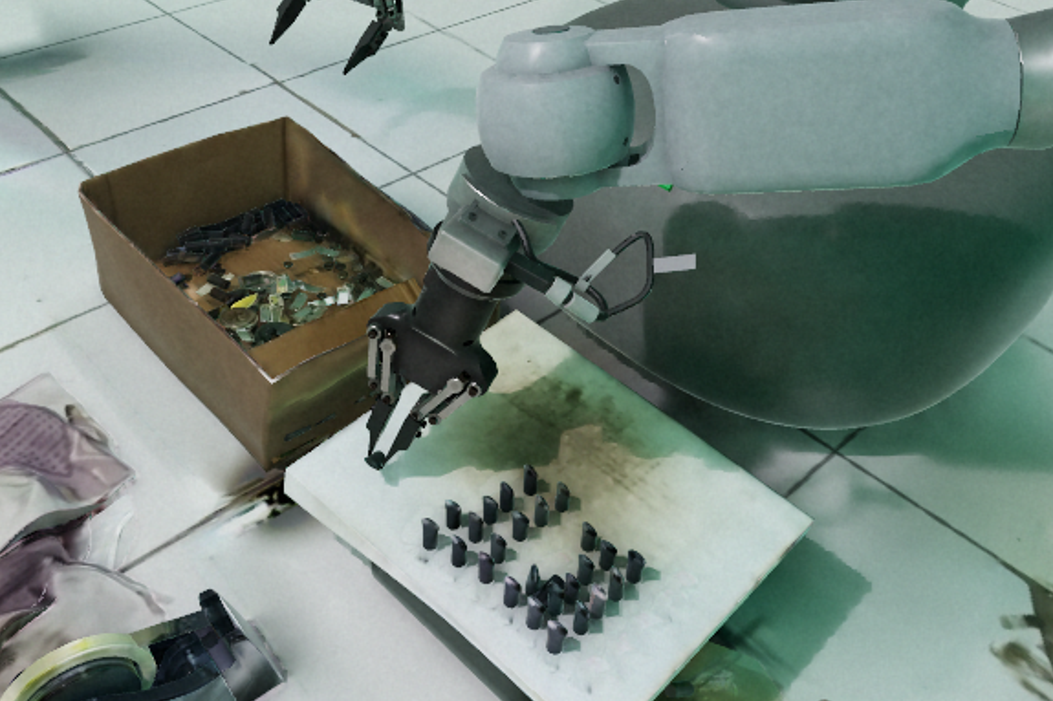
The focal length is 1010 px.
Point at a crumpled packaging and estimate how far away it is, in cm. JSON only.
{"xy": [17, 462], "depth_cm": 85.9}
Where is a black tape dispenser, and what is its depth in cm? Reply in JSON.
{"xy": [222, 665], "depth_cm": 69.8}
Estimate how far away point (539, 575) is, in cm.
66.5
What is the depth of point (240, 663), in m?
0.700
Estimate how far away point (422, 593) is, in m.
0.677
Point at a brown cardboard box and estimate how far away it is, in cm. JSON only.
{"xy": [358, 211], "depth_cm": 113.4}
